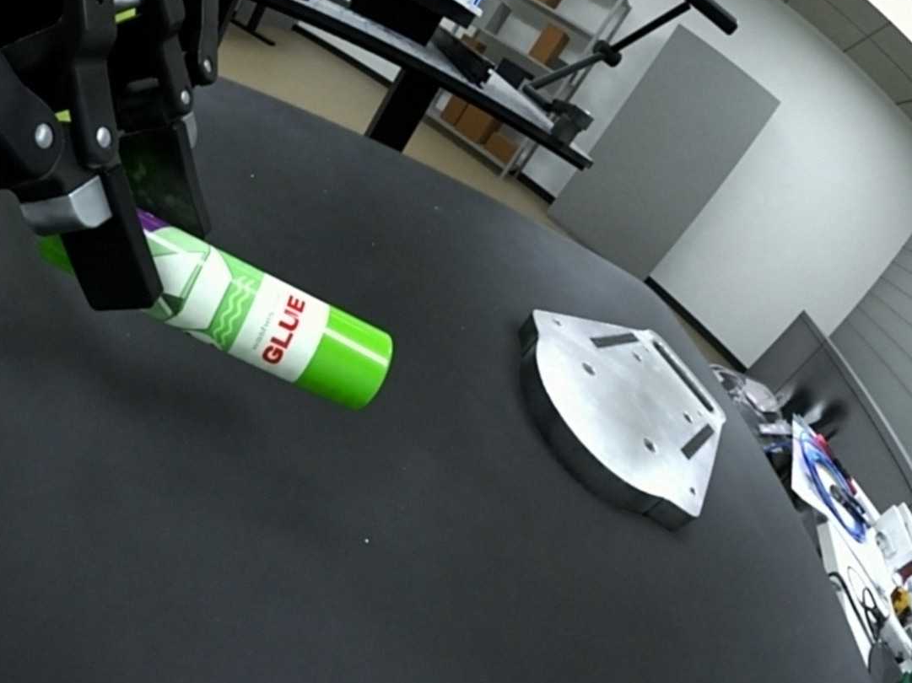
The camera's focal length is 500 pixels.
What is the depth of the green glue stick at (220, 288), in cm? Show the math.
Physical size ≈ 2.5 cm
Opposite edges: (195, 337), (236, 258)
Size in the image = √((236 - 195)² + (337 - 258)²) = 89 px
Distance from the camera = focal length × physical size / size in the image = 500 × 2.5 / 89 = 14.0 cm
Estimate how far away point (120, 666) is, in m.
0.10
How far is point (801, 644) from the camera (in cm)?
23.6
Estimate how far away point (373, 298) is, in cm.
30.2
